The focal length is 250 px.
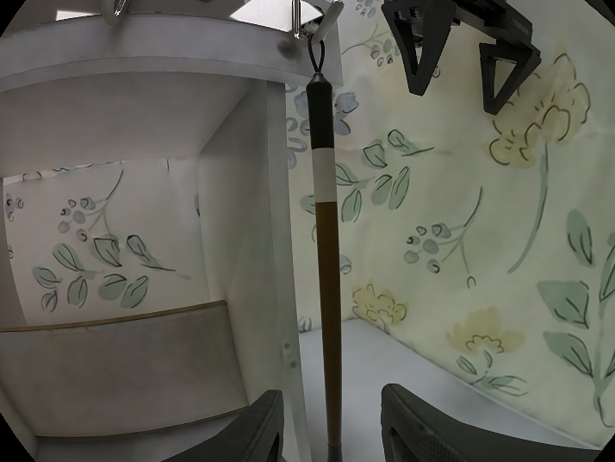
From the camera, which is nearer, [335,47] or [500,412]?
[335,47]

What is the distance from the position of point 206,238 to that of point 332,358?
0.775 feet

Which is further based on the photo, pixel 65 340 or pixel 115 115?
pixel 65 340

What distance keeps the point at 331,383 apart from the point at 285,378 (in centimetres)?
4.0

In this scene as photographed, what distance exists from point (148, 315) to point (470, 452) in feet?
0.80

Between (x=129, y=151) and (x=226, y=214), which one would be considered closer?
(x=226, y=214)

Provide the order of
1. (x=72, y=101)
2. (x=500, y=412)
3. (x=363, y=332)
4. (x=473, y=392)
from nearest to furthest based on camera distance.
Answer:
(x=72, y=101) → (x=500, y=412) → (x=473, y=392) → (x=363, y=332)

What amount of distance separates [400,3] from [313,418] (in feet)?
1.30

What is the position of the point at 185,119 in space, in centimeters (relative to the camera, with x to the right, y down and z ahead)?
(-9.0, -8.1, 15.7)

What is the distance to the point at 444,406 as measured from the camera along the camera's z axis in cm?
21.5

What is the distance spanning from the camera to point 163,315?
194 millimetres

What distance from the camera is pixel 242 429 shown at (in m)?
0.04

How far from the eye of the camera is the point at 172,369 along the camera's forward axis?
199 millimetres

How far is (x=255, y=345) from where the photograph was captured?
0.542ft

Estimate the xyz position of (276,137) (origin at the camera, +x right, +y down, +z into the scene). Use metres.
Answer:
(-0.014, -0.042, 0.108)

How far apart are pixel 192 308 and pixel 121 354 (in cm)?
8.9

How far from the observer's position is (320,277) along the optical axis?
0.299 ft

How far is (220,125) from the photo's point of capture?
7.23 inches

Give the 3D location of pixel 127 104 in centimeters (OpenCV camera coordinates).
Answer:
(-10.7, -7.3, 10.9)

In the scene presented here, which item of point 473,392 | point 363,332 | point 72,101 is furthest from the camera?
point 363,332

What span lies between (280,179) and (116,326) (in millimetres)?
201

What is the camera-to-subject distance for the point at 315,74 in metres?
0.08

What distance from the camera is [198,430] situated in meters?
0.20
